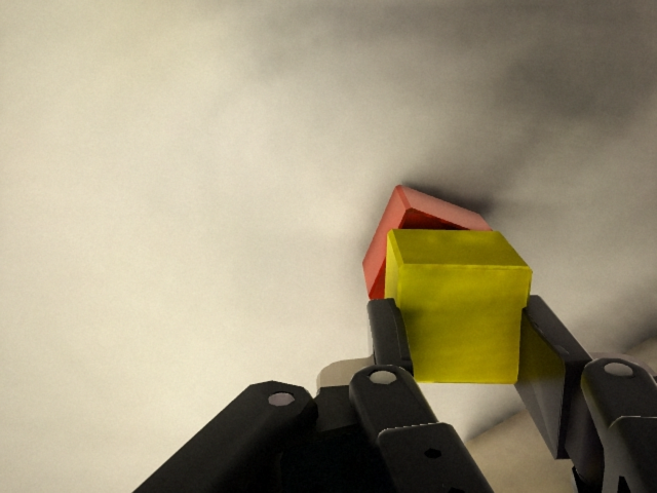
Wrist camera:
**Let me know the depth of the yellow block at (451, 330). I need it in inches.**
Roughly 6.3in.

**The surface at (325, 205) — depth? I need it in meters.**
Roughly 0.217m.

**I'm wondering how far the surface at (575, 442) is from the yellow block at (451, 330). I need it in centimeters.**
Roughly 3.8cm.

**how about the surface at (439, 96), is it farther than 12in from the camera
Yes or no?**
No.

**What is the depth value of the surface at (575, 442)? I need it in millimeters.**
Roughly 132mm.

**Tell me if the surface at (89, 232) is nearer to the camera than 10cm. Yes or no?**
No.

